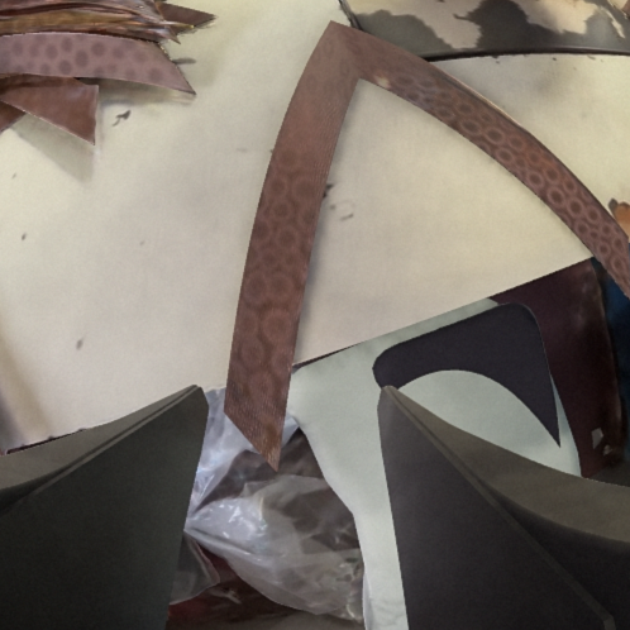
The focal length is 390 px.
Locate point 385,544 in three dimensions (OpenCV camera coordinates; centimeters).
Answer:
(8.0, 26.2, 39.0)

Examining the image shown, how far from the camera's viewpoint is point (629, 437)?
3.010 ft

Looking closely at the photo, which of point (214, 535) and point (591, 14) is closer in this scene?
point (591, 14)

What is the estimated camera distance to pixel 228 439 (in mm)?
643

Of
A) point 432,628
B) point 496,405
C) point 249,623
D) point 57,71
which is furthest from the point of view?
point 249,623

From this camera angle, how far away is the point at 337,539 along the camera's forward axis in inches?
25.77

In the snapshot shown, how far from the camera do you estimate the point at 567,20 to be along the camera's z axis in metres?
0.160

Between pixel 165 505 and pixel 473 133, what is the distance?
6.99 inches

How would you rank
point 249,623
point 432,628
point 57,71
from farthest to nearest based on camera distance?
point 249,623, point 57,71, point 432,628

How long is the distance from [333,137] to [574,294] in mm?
1035

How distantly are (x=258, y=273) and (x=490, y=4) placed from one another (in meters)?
0.202

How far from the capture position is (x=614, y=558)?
0.061 feet

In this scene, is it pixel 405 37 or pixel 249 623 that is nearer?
pixel 405 37

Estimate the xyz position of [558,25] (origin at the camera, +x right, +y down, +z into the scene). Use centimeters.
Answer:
(14.9, -17.5, 16.0)

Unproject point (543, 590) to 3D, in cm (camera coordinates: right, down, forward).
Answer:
(2.1, 2.5, 2.5)

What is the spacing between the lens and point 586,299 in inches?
35.83

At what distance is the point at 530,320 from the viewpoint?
0.431 m

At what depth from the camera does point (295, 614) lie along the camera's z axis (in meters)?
0.869

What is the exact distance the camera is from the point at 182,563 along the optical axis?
0.693 metres

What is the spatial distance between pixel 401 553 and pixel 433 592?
2.4cm

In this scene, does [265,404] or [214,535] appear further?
[214,535]

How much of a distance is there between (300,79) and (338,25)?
0.037 metres

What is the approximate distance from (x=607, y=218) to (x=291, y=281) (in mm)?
156
